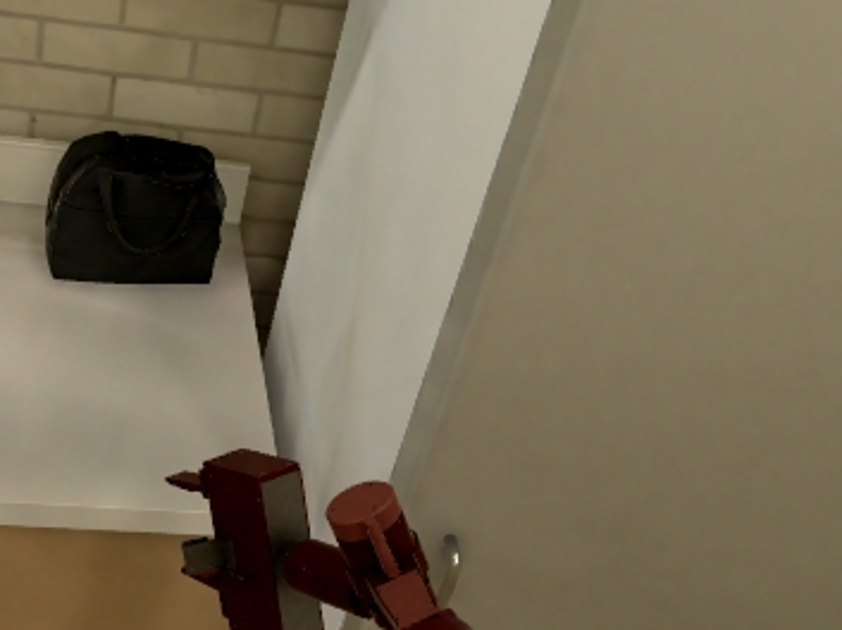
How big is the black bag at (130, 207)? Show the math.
True size ≈ 25.2 cm
Edge pixels: (45, 207), (223, 207)
Apparent size = 223 − 45 = 178 px
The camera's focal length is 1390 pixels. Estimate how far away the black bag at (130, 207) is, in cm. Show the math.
Distance from the camera = focal length × true size ÷ apparent size = 1390 × 25.2 ÷ 178 = 196.8 cm
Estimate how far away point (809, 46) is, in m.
1.095
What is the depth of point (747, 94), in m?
1.117
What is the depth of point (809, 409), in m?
1.364
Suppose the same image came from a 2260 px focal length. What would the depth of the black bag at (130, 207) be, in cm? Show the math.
Distance from the camera = focal length × true size ÷ apparent size = 2260 × 25.2 ÷ 178 = 320.0 cm
